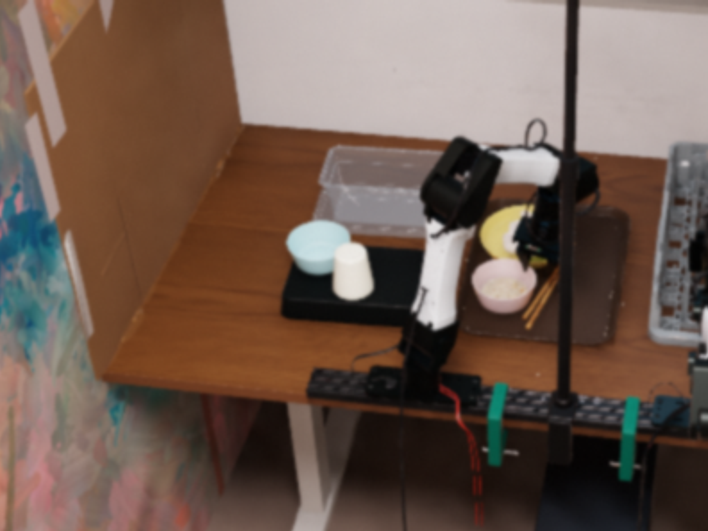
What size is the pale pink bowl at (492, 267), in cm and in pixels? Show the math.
True size ≈ 11.3 cm
Edge pixels: (473, 286), (534, 286)
Size in the image = 534 - 473 = 61 px
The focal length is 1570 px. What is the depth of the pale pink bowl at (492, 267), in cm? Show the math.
Distance = focal length * true size / size in the image = 1570 * 11.3 / 61 = 290.8 cm
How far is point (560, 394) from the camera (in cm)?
268.4
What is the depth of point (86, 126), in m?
2.641
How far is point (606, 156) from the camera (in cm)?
328.7
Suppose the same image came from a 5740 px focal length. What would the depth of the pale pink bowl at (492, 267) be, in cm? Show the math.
Distance = focal length * true size / size in the image = 5740 * 11.3 / 61 = 1063.3 cm
